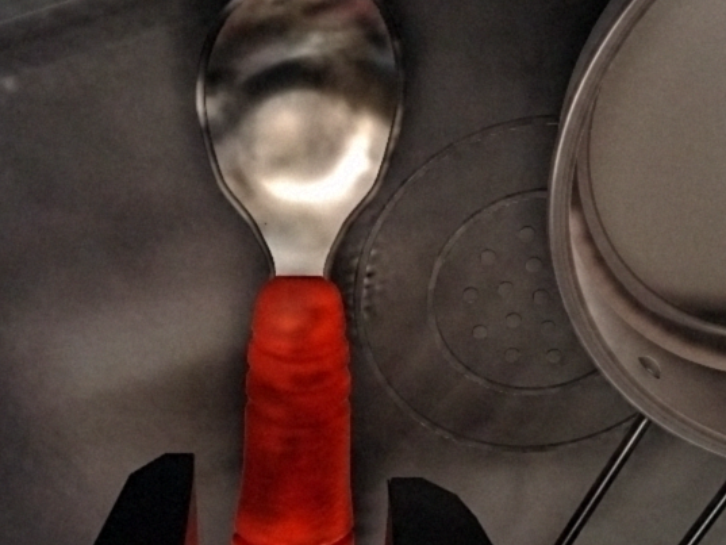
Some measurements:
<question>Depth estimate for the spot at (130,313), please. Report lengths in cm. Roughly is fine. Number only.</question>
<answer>18</answer>
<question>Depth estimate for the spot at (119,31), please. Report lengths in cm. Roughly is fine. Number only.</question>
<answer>16</answer>
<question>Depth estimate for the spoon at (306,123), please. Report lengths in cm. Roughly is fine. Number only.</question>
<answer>17</answer>
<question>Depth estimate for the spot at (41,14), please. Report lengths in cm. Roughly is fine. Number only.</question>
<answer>15</answer>
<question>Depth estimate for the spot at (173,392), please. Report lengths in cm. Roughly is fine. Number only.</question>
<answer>19</answer>
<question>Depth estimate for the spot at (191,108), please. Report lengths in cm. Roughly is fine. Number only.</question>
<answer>17</answer>
